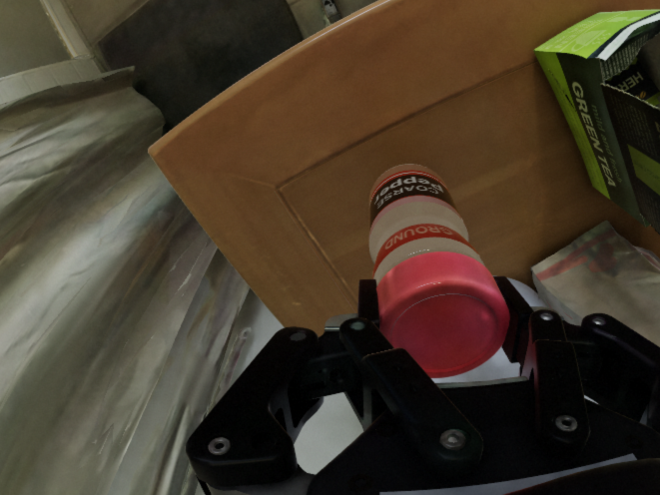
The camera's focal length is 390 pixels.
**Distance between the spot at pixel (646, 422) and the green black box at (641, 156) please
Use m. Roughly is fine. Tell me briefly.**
Roughly 0.16 m.

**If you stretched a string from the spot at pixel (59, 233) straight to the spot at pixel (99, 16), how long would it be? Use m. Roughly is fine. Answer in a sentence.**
It comes to 0.83 m.

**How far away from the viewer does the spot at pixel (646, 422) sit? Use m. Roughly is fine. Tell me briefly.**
Approximately 0.07 m.

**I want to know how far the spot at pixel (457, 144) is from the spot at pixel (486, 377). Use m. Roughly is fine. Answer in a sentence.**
My estimate is 0.17 m.

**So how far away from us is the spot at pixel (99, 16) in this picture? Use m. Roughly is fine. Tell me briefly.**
0.99 m.

